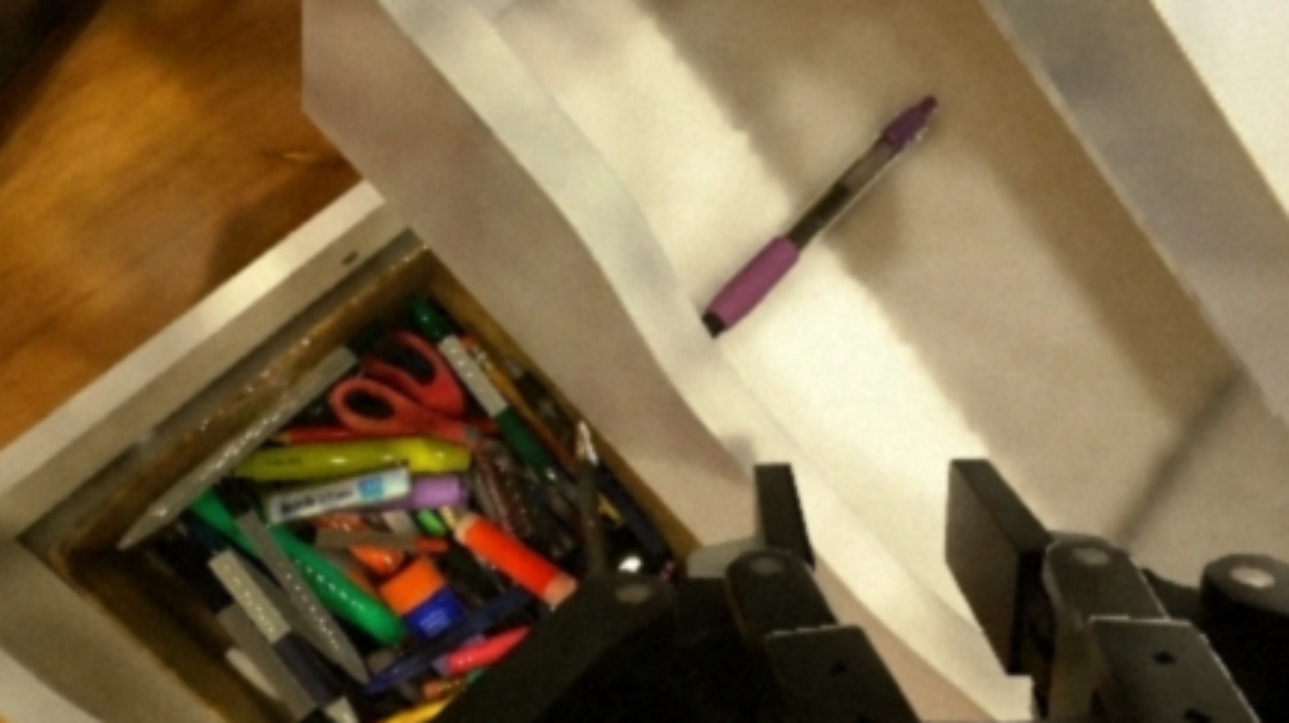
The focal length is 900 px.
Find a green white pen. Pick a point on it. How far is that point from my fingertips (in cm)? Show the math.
Where the fingertips would meet: at (869, 510), depth ≈ 17.0 cm
Green white pen: at (523, 434), depth ≈ 45.1 cm
Forward = object depth − fingertip depth = 45.1 − 17.0 = 28.1 cm
Right of the fingertips ≈ -12.0 cm
Down from the fingertips ≈ 0.3 cm
Distance = √(forward² + right² + down²) = √(28.1² + (-12.0)² + 0.3²) = 30.6 cm
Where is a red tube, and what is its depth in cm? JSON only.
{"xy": [505, 555], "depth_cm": 44.4}
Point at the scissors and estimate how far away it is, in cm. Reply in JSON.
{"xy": [445, 383], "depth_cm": 44.5}
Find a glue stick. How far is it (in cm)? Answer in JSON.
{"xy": [416, 588], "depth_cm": 43.2}
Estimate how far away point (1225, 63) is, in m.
0.192
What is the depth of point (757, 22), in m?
0.314
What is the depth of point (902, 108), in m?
0.336
